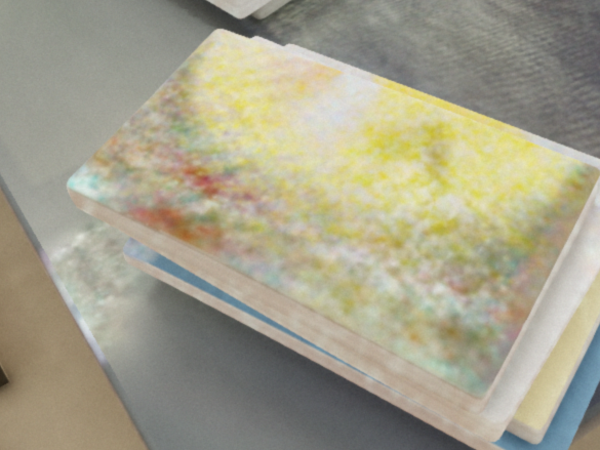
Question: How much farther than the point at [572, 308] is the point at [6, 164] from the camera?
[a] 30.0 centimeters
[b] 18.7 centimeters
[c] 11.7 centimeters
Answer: b

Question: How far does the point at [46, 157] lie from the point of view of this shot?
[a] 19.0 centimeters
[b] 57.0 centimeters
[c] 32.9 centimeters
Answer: b

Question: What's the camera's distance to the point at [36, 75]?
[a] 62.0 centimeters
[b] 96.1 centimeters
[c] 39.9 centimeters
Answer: a

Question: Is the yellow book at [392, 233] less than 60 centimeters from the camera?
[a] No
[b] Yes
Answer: b

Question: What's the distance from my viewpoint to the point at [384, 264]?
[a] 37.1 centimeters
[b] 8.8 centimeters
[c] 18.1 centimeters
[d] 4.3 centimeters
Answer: a

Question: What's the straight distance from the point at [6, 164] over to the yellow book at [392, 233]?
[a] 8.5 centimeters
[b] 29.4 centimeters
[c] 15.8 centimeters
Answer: b

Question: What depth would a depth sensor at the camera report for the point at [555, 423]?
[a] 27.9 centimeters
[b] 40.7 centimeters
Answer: b

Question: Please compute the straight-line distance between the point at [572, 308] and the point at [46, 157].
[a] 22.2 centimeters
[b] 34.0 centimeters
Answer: b

